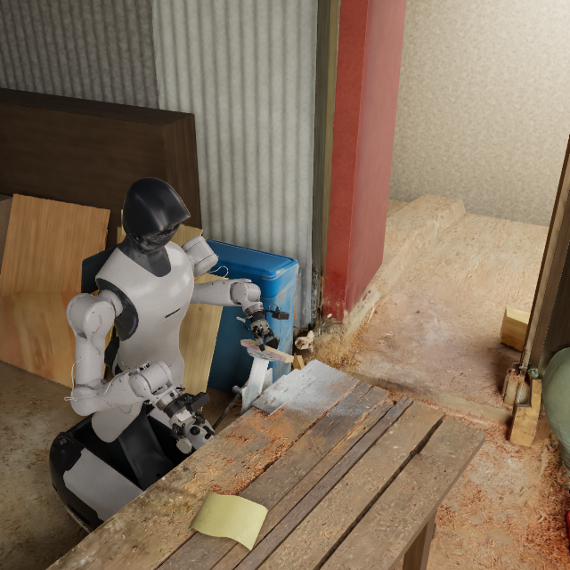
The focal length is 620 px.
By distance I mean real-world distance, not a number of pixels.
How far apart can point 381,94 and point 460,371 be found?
1678 millimetres

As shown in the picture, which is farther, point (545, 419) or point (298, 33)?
point (545, 419)

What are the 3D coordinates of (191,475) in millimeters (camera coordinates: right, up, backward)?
(-312, -632, -2064)

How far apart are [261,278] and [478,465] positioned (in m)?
1.444

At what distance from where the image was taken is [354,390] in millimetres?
2457

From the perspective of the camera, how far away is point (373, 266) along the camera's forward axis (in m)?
4.219

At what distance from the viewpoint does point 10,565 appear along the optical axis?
101.66 inches

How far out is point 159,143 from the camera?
3.126 meters

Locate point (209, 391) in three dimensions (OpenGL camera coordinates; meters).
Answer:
(-0.436, -0.616, -3.595)

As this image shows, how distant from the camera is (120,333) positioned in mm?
2178

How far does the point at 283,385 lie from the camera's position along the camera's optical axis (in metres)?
2.470

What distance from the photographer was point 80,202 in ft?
11.711

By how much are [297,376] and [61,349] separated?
174.4 centimetres

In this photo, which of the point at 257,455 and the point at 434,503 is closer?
the point at 434,503

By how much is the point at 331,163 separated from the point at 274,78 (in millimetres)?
521

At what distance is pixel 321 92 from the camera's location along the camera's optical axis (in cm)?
303.2

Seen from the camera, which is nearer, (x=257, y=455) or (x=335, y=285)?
(x=257, y=455)
